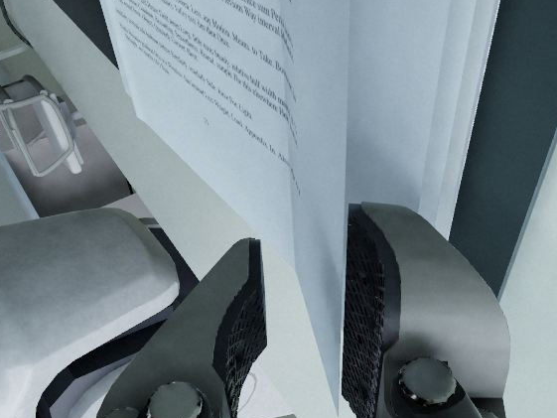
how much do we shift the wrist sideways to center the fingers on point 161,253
My estimate is 0.145 m left.
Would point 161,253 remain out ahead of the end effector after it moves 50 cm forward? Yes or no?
No
